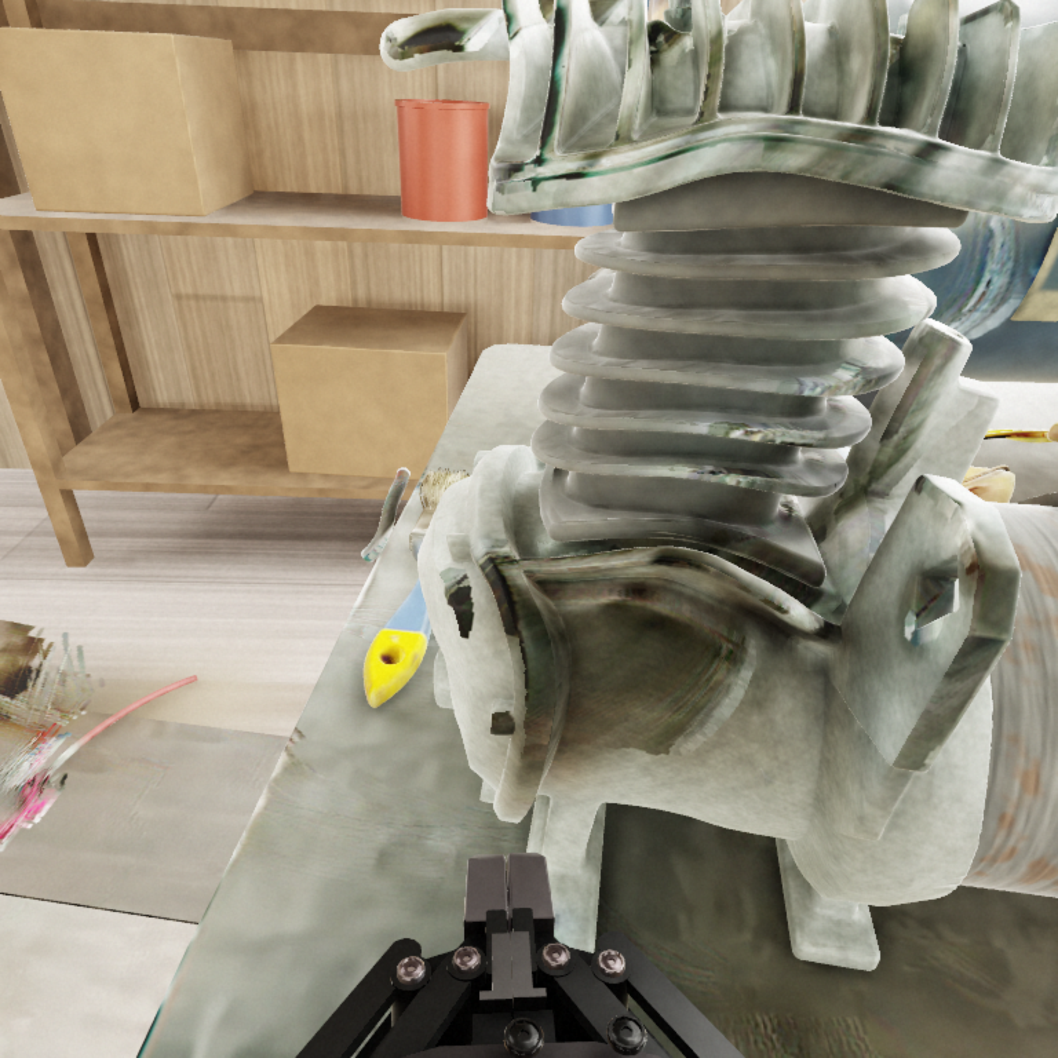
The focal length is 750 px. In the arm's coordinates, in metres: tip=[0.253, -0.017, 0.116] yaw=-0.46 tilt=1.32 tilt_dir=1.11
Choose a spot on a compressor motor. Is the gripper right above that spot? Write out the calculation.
Compressor motor: at (831, 612)
Where the gripper would land: (500, 1043)
Gap right in the image ≈ 0.086 m
Gap up in the image ≈ 0.046 m
Image right, in the arm's axes = (cos(yaw), sin(yaw)) = (cos(-0.46), sin(-0.46)) = (0.896, -0.444)
Image up, in the arm's axes = (-sin(yaw), cos(yaw)) = (0.444, 0.896)
Move = gap right × image right + gap up × image up = 0.086 × (0.896, -0.444) + 0.046 × (0.444, 0.896) = (0.097, 0.003) m
Goal = tip + move = (0.253, -0.017) + (0.097, 0.003) = (0.350, -0.014) m
Distance to move = √(0.097² + 0.003²) = 0.097 m
Lined up (within 0.02 m)? 0.097 ≥ 0.02, so no
